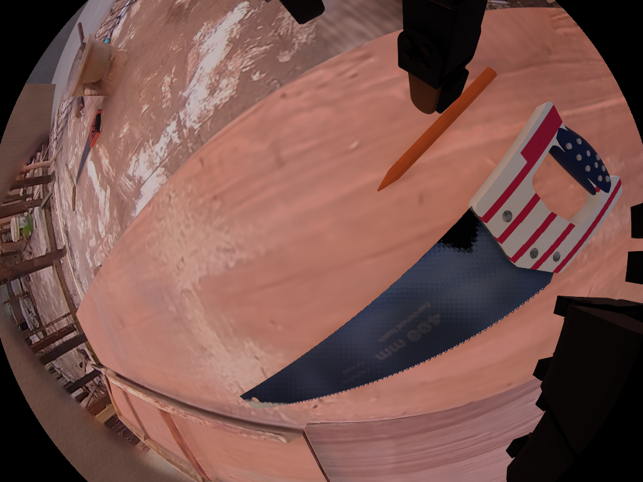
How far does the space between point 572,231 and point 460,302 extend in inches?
4.85

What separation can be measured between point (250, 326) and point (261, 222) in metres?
0.130

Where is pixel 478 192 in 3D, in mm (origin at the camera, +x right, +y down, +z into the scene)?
(121, -38, 147)

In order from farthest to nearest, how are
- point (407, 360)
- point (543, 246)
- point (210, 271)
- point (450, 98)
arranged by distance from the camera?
1. point (210, 271)
2. point (407, 360)
3. point (543, 246)
4. point (450, 98)

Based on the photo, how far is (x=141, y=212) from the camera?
0.921 ft

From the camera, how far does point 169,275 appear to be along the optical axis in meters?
0.287

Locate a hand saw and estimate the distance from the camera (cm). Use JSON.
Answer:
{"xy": [513, 221], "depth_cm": 13.0}

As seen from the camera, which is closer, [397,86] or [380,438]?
[397,86]

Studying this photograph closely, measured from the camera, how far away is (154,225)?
0.275 metres

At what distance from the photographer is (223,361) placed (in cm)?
29.6

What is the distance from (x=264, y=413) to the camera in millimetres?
298

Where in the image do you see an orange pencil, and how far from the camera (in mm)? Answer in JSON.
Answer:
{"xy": [427, 142], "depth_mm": 149}

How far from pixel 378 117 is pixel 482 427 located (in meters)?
0.429

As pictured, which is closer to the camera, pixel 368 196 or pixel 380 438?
pixel 368 196

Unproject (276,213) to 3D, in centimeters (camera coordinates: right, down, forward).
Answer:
(-4.1, -2.5, 20.8)

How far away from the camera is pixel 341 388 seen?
0.227 m

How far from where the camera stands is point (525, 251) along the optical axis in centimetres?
13.0

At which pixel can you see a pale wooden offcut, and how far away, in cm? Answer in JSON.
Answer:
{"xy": [73, 187], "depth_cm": 68.9}

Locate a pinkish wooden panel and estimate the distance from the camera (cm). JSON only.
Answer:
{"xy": [159, 425], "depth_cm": 57.0}

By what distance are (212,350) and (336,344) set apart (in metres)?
0.210

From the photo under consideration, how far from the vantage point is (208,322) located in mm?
281

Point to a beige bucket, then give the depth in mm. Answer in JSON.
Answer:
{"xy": [116, 77], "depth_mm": 428}
